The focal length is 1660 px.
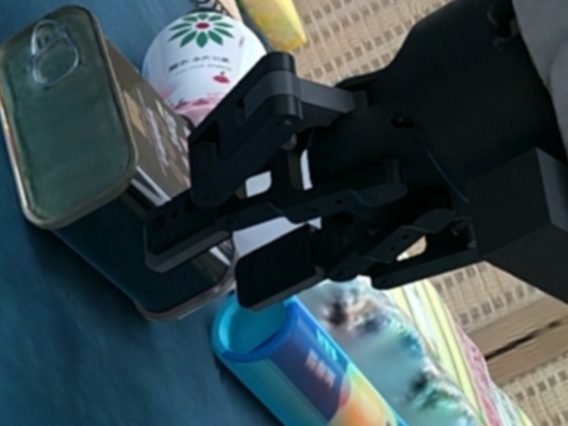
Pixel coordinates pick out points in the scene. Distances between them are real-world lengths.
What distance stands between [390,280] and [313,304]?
208 millimetres

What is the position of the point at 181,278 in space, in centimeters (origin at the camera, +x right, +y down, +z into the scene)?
(-4.1, 2.6, 66.4)

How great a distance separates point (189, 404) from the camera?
0.693 metres

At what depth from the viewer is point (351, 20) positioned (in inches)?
68.16

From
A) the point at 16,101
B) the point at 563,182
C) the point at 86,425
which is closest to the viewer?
the point at 563,182

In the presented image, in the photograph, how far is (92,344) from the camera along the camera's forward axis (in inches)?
24.49

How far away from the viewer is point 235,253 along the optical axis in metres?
0.679

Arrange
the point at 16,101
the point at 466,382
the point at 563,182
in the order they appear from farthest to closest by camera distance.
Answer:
the point at 466,382, the point at 16,101, the point at 563,182

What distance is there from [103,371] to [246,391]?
171 mm

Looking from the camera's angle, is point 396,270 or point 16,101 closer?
point 396,270

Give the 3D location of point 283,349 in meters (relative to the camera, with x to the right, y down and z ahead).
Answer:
(0.000, 0.061, 0.744)

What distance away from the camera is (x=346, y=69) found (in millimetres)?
1714

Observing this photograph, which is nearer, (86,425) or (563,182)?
(563,182)

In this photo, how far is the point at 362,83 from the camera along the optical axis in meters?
0.536

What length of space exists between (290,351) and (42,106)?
0.572 feet

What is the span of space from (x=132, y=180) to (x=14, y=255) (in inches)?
2.09

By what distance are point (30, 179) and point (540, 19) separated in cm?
22.7

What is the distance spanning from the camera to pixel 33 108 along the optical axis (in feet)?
2.126

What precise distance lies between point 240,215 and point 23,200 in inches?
3.99

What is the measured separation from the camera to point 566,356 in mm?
1526

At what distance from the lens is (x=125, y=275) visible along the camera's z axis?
0.653m

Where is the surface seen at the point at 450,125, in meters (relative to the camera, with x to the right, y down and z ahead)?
(0.051, -0.027, 0.515)
